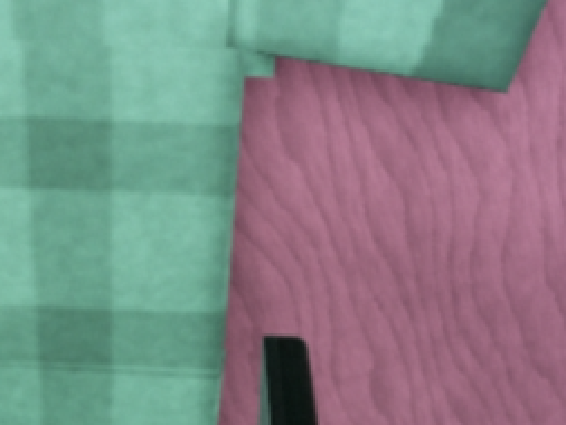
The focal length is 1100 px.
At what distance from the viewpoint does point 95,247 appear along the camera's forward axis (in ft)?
0.648

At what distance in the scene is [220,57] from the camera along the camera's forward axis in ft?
0.588

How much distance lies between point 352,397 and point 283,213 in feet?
0.156

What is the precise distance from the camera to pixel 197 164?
190mm

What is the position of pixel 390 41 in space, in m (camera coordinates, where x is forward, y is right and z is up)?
(0.180, 0.017, 0.027)

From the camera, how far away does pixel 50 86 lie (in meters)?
0.180

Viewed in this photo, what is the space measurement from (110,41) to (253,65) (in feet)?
0.078

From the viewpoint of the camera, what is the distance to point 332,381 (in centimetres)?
22.4

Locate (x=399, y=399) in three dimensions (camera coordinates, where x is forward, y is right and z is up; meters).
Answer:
(0.228, 0.024, -0.039)

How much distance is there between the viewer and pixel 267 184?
0.198 metres

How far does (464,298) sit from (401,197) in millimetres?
27

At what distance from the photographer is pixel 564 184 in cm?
20.2

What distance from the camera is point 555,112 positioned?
194 mm

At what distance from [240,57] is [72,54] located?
27 millimetres

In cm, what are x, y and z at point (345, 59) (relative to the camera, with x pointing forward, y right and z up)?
(18.1, 1.0, 2.5)

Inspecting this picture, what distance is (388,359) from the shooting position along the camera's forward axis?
22.2cm
